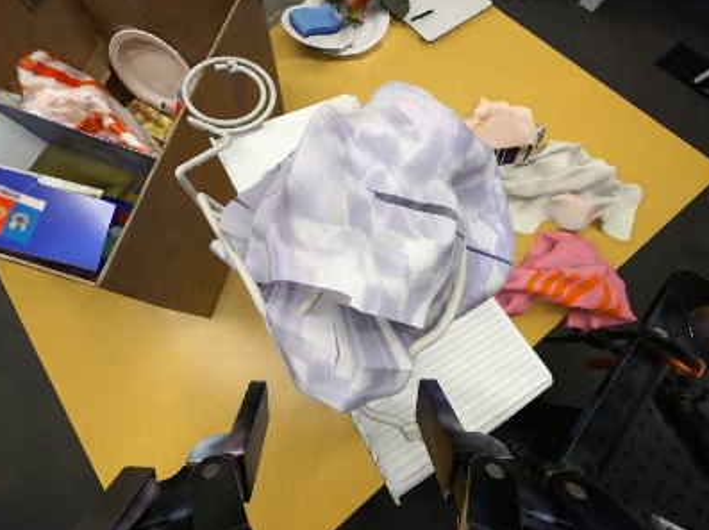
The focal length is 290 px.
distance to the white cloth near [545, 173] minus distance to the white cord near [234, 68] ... 28.2 centimeters
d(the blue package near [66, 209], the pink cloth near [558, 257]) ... 71.1 centimeters
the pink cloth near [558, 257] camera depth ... 54.7 centimeters
